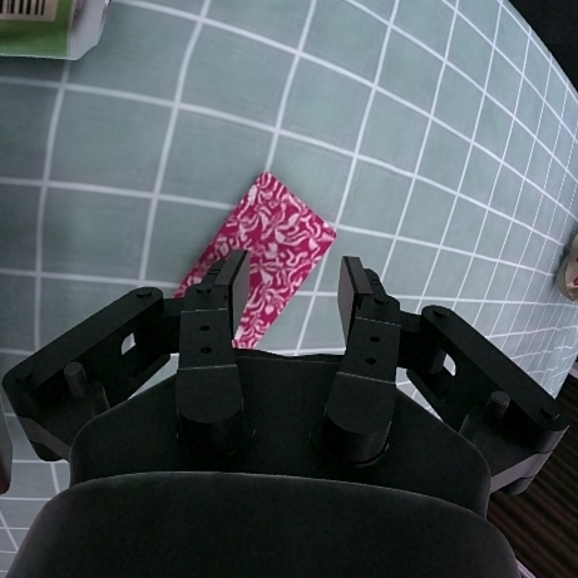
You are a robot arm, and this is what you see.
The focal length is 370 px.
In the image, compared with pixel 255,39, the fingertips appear lower.
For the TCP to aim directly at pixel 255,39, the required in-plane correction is 2 centimetres to the left and 10 centimetres up.
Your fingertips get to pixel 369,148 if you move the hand 4 centimetres to the right, 5 centimetres up and 6 centimetres forward.
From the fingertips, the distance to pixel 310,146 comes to 6 centimetres.
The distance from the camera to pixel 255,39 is 14 centimetres.
